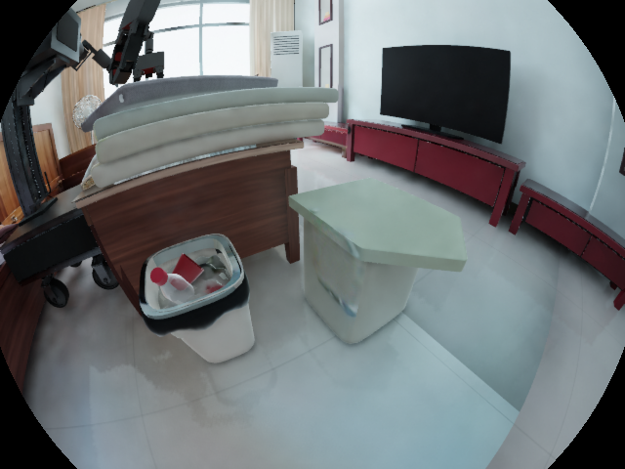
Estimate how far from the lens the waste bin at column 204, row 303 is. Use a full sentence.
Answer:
The waste bin at column 204, row 303 lies at roughly 0.372 meters from the camera.
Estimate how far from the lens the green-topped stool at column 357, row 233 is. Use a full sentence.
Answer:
The green-topped stool at column 357, row 233 lies at roughly 0.438 meters from the camera.
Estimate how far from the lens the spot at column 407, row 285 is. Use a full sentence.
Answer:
The spot at column 407, row 285 lies at roughly 0.590 meters from the camera.
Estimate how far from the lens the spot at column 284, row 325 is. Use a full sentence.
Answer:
The spot at column 284, row 325 lies at roughly 0.652 meters from the camera.
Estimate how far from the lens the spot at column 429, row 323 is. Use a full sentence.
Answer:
The spot at column 429, row 323 lies at roughly 0.632 meters from the camera.
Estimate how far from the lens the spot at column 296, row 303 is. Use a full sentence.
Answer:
The spot at column 296, row 303 lies at roughly 0.728 meters from the camera.
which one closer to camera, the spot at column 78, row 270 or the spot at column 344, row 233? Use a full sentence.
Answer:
Between the spot at column 78, row 270 and the spot at column 344, row 233, the one that comes first in depth is the spot at column 344, row 233.
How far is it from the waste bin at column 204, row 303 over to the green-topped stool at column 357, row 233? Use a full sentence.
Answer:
In the real scene, the waste bin at column 204, row 303 and the green-topped stool at column 357, row 233 are separated by 0.319 meters, point to point.
